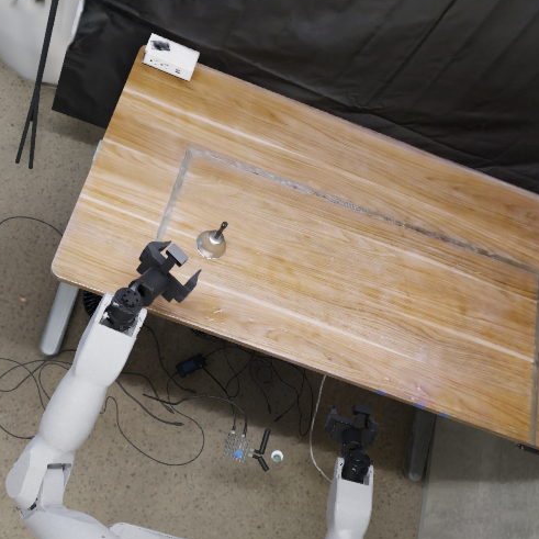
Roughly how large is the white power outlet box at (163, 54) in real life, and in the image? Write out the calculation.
Actual span: about 13.7 cm
Endpoints: (146, 47), (194, 67)
Span in pixels = sqrt((194 - 146)^2 + (67 - 47)^2) = 52 px
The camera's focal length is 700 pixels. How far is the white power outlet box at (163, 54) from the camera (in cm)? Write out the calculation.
Distance = focal length * actual span / span in pixels = 700 * 13.7 / 52 = 184.4 cm
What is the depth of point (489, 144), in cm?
189.8
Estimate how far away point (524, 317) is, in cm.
186.0
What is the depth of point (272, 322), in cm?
169.6
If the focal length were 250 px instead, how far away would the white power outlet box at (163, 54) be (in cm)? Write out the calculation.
Distance = focal length * actual span / span in pixels = 250 * 13.7 / 52 = 65.9 cm
